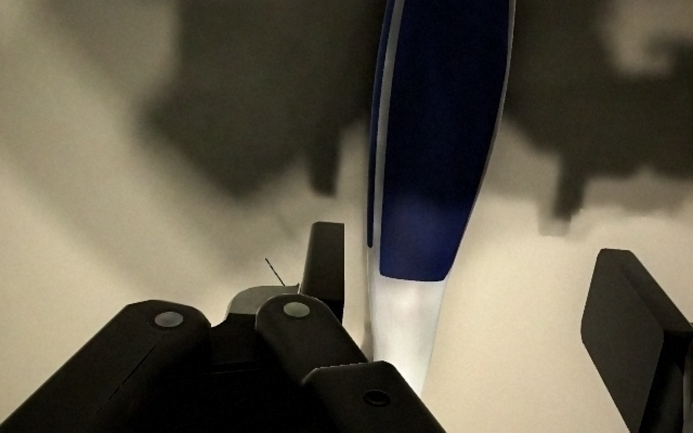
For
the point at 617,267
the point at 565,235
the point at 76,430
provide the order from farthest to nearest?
the point at 565,235 → the point at 617,267 → the point at 76,430

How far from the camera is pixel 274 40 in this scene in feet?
0.609

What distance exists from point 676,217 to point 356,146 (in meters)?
0.082

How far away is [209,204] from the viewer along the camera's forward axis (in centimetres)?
20.0

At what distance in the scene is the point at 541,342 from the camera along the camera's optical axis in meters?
0.214

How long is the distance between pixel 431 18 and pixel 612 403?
0.403ft

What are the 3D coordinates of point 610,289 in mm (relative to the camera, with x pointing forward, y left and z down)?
(158, -52, 14)

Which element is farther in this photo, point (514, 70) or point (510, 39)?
point (514, 70)

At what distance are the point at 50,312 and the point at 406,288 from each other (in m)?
0.098

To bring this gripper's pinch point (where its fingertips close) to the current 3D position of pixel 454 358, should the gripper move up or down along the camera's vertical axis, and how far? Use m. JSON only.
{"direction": "down", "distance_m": 0.027}

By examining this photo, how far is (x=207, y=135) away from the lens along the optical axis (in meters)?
0.194

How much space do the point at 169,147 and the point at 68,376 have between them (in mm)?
103

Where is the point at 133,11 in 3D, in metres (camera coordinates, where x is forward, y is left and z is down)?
(0.183, 0.049, -0.047)

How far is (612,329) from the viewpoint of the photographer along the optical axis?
0.155 metres

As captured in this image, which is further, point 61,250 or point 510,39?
point 61,250

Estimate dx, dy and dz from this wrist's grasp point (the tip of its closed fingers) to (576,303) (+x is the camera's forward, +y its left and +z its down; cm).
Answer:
(3.8, -3.5, 1.1)

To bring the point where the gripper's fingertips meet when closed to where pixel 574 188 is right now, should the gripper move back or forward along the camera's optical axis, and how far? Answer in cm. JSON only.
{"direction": "forward", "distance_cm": 2.6}

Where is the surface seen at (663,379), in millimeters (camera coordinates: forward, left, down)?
(134, -53, 27)

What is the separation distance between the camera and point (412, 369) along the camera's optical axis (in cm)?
18.6

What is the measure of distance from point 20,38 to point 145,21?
30 mm

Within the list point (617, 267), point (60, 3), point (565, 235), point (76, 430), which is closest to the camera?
point (76, 430)

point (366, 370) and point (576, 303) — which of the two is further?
point (576, 303)

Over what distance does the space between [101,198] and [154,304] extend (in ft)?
0.296

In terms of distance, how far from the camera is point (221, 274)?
8.17 inches

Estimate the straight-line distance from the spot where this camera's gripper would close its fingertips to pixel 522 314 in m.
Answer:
0.047

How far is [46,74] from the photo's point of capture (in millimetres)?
189

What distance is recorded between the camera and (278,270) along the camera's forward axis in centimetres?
20.7
